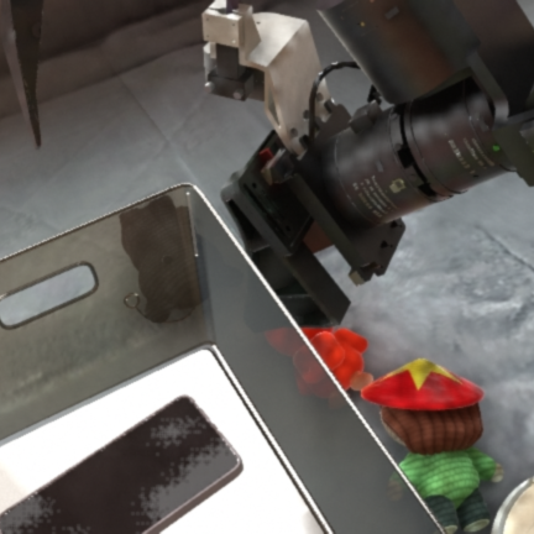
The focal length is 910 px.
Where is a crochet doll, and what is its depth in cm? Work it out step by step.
Location: (435, 445)
Edge pixels: (406, 364), (490, 516)
Size in the image = √((490 − 406)² + (516 − 364)²) = 174 px
Real size ≈ 10.0 cm
Distance from the camera = focal length × real size / size in the image = 910 × 10.0 / 174 = 52.3 cm
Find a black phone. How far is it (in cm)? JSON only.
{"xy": [103, 486], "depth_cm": 54.5}
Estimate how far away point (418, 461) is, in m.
0.53
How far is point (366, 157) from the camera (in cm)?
47.6
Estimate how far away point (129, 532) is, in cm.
52.6
